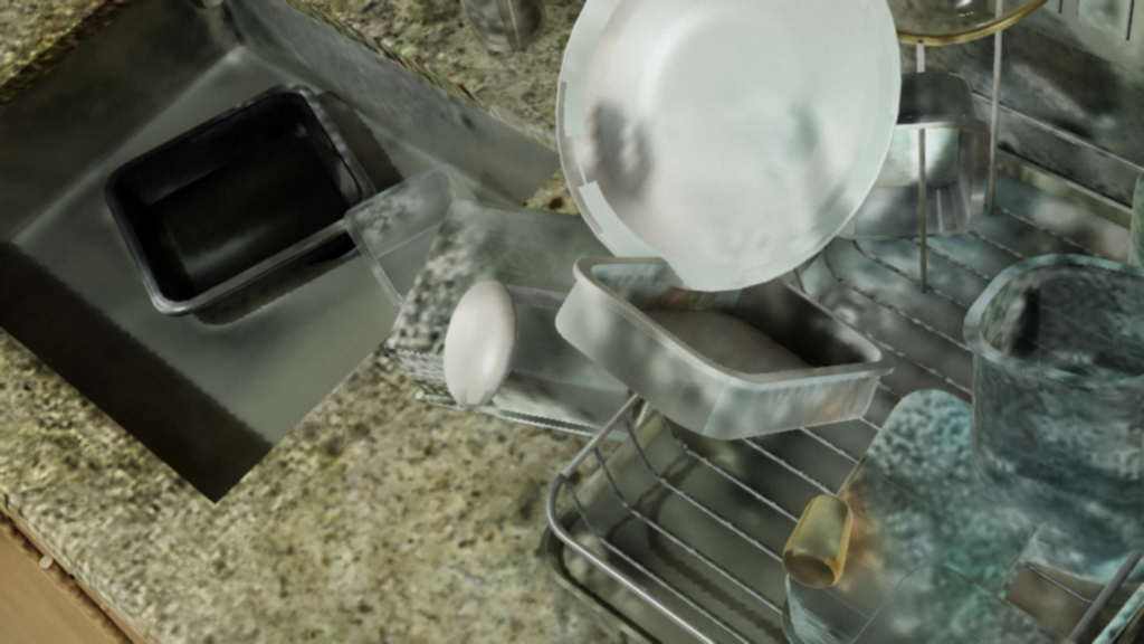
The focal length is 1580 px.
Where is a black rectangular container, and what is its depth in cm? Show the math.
Location: (196, 252)
Edge pixels: (131, 257), (347, 146)
Span in pixels = √((347 - 131)² + (257 - 146)²) = 243 px
Actual span ≈ 20.8 cm
Distance = focal length · actual span / span in pixels = 1580 · 20.8 / 243 = 135.2 cm
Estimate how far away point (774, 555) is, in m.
0.954
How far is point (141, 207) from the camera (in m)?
1.432
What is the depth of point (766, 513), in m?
0.977
